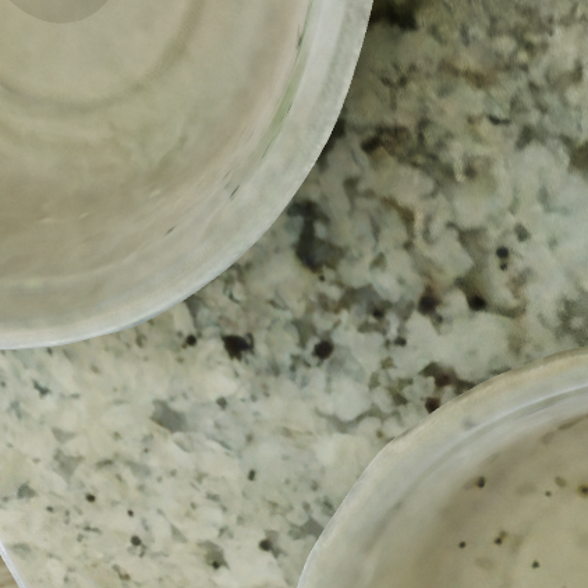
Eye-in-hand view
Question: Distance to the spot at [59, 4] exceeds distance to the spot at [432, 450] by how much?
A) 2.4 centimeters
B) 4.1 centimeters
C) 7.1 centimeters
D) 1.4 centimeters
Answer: C) 7.1 centimeters

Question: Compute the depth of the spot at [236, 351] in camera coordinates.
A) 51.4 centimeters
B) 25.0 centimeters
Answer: B) 25.0 centimeters

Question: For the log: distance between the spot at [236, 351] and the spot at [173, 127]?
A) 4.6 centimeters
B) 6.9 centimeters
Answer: B) 6.9 centimeters

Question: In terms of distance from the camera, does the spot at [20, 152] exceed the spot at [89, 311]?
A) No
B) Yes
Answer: B) Yes

